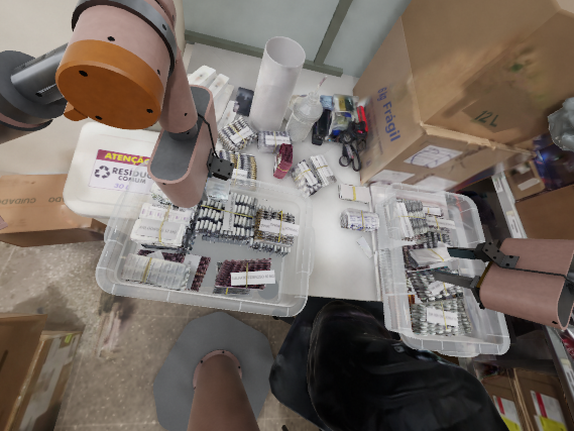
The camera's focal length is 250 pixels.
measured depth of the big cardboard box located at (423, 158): 60.8 cm.
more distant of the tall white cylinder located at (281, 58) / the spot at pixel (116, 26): The tall white cylinder located at (281, 58).
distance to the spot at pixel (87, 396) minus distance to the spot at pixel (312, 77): 16.4 cm.
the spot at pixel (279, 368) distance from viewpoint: 84.1 cm.
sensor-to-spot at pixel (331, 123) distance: 69.5 cm.
